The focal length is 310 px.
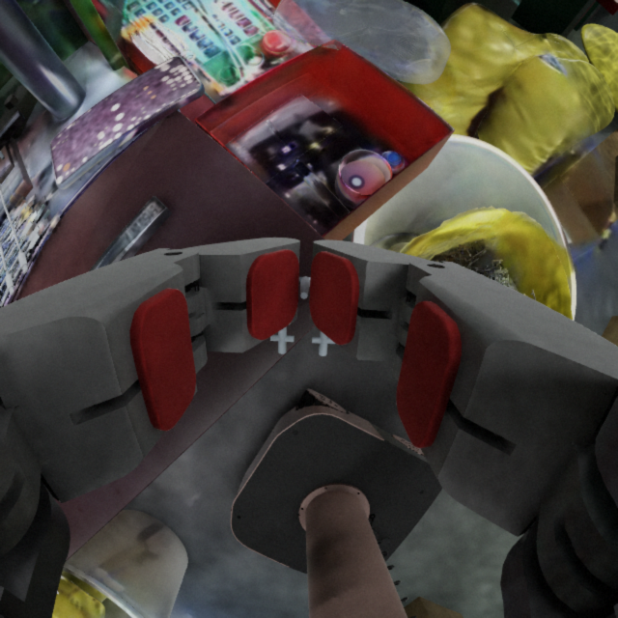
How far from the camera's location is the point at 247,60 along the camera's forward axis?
269 mm

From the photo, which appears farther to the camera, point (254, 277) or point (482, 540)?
point (482, 540)

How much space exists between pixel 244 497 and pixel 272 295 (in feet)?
2.624

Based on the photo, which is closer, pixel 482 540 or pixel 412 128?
pixel 412 128

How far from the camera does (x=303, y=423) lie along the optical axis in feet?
2.406

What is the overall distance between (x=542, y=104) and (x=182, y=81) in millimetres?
1225

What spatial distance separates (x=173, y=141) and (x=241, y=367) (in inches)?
7.76

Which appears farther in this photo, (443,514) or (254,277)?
(443,514)

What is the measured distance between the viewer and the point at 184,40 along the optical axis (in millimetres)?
244

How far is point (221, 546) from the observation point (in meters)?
0.905

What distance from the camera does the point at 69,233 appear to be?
0.692 feet

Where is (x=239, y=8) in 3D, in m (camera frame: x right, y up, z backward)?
(-0.086, 0.376, -0.250)

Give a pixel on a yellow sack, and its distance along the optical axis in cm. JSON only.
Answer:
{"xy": [566, 106], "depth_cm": 73.9}

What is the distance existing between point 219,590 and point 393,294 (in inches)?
57.93

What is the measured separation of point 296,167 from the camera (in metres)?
0.330

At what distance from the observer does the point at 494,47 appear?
0.607 metres

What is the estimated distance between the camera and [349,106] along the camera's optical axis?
356mm

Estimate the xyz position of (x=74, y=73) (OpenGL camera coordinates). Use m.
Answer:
(-0.298, 0.299, -0.230)

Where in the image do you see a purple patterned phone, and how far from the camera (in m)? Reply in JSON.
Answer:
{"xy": [175, 75], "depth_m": 0.217}
